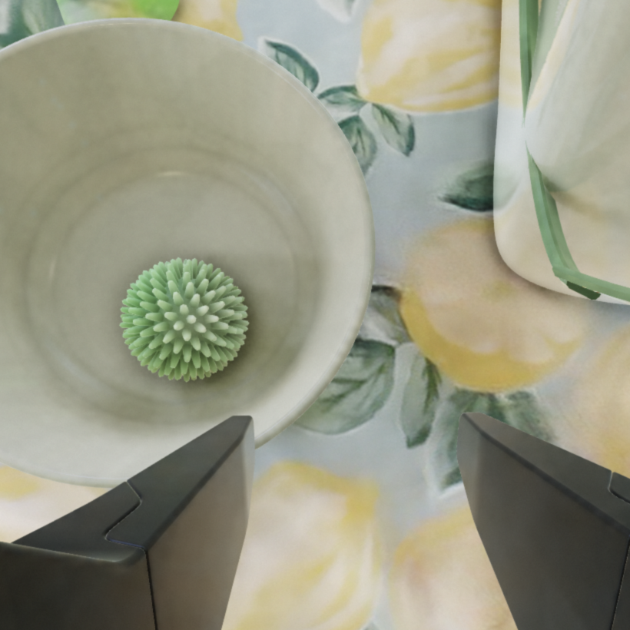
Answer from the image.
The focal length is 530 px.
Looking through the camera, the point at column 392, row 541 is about 20.6 cm away.
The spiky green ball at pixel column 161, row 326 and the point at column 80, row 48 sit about 9.3 cm from each other.
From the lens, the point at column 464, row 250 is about 23.1 cm away.
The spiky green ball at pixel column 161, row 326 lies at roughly 17.8 cm from the camera.
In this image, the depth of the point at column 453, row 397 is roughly 21.7 cm.
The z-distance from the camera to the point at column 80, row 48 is 18.2 cm.
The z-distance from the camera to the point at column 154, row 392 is 20.9 cm.
